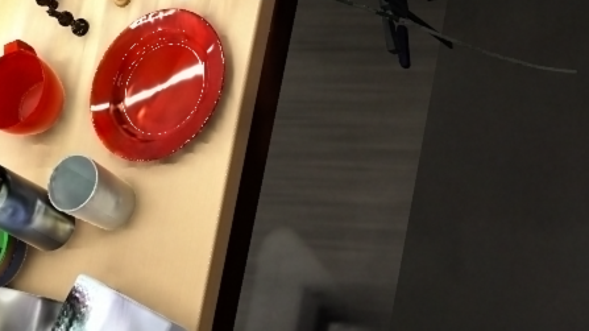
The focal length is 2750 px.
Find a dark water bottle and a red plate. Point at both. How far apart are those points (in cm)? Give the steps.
Dark water bottle: at (30, 223), depth ≈ 430.6 cm
Red plate: at (160, 58), depth ≈ 441.6 cm
Offset in the image plane ≈ 32.3 cm
Depth offset = 441.6 − 430.6 = 11.0 cm
Distance = √(offset in the image plane² + depth offset²) = √(32.3² + 11.0²) = 34.1 cm
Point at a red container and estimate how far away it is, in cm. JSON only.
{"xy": [21, 96], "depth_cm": 455.7}
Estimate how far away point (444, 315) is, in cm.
509.8
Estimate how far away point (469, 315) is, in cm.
506.8
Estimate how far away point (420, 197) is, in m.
5.230
